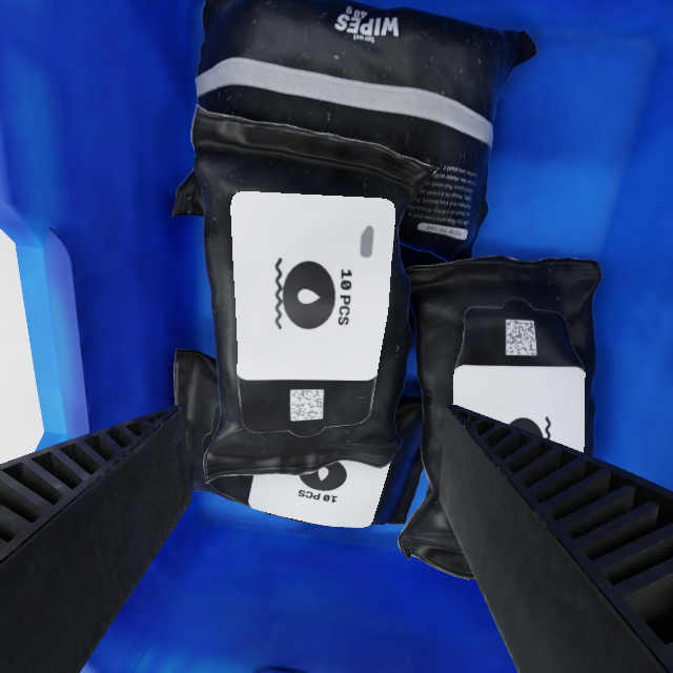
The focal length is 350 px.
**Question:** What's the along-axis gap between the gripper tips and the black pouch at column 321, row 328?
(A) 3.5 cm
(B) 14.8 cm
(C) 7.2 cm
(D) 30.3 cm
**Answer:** (A)

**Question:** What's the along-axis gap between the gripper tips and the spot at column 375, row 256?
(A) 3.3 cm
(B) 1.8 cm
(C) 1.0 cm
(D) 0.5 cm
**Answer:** (A)

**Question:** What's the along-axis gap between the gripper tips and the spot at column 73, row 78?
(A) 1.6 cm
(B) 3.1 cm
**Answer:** (B)

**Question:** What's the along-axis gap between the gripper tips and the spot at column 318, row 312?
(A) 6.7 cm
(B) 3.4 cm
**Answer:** (B)

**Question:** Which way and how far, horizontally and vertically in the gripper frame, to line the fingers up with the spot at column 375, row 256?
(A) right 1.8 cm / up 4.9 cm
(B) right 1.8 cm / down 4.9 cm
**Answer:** (A)

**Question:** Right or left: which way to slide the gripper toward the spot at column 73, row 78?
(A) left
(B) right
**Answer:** (A)

